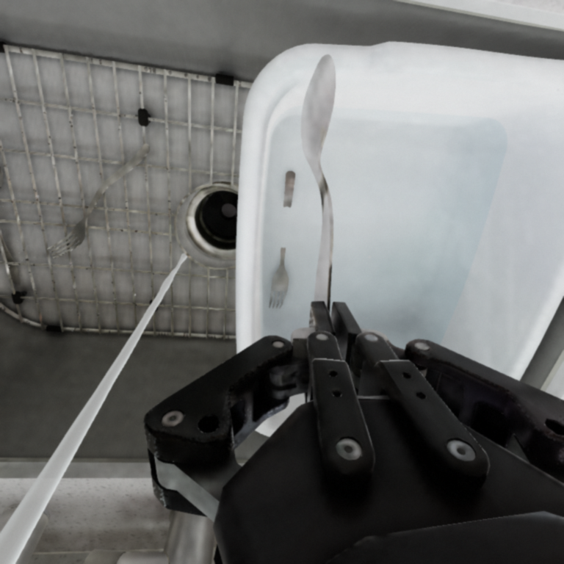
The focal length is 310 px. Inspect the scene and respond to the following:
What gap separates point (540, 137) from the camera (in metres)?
0.30

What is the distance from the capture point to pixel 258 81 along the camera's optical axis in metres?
0.21

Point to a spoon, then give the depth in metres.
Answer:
(321, 86), 0.161 metres

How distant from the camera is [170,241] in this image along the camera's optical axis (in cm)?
42.9

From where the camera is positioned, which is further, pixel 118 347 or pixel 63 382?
pixel 118 347

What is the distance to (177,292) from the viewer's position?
0.49m

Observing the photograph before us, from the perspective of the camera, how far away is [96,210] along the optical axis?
42.7 cm

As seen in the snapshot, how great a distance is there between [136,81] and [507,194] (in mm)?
445

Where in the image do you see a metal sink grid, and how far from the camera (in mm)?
(21,295), 445 mm

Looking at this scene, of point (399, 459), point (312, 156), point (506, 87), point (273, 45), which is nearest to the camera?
point (399, 459)

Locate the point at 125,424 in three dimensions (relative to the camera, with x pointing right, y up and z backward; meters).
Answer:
(-0.183, -0.166, -0.361)

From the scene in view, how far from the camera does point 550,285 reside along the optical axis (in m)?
0.30

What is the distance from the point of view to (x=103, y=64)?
1.128ft

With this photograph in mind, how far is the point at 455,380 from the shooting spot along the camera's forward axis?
4.49 inches

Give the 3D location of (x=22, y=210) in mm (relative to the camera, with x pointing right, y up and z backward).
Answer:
(-348, 96, -416)

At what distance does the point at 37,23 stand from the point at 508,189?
51.7 centimetres

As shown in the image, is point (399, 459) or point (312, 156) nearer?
point (399, 459)

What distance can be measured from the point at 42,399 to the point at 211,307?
239 millimetres

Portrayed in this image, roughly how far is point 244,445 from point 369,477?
0.33m

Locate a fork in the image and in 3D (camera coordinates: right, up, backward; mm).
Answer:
(80, 230), at (-261, 66, -402)
